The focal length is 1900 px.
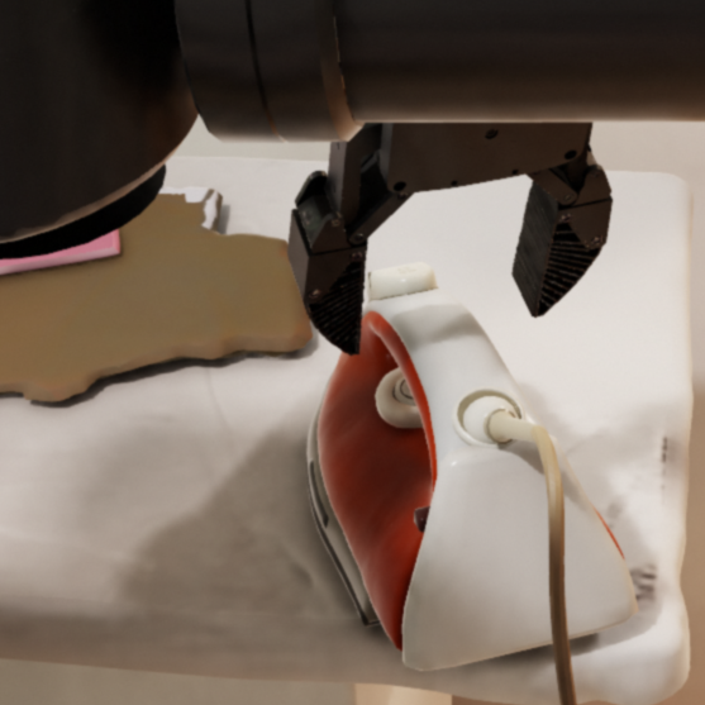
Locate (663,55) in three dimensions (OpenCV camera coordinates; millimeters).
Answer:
(58, -56, 360)

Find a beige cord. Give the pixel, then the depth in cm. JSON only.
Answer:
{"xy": [558, 561], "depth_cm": 69.1}

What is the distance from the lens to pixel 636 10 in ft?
1.16

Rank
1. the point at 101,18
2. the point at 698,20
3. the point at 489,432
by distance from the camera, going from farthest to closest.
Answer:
the point at 489,432
the point at 101,18
the point at 698,20

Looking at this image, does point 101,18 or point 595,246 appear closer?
point 101,18

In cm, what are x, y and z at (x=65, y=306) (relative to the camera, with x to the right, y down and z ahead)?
(-15.9, -2.5, 105.3)

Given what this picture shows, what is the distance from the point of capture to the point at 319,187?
76.4cm

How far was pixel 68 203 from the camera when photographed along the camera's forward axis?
0.40 metres

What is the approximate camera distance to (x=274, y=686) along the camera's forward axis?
3.220ft

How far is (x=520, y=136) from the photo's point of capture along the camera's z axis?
0.72 metres

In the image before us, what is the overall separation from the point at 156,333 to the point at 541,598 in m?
0.32

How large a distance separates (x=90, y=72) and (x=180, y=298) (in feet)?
2.18

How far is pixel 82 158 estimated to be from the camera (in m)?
0.40

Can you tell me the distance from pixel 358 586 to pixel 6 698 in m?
0.28

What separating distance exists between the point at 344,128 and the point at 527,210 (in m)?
0.43

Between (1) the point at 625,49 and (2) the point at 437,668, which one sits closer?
(1) the point at 625,49

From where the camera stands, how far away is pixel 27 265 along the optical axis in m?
1.08

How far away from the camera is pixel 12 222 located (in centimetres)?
40.1
